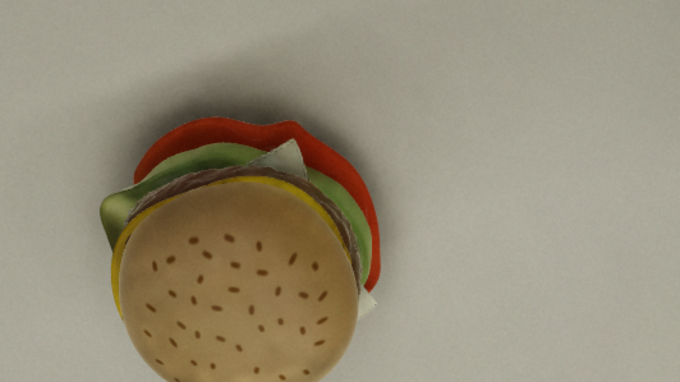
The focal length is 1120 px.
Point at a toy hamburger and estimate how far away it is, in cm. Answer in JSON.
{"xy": [196, 262], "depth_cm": 28.3}
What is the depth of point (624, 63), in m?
0.318
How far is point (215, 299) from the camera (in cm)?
28.4
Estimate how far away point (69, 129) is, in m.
0.330
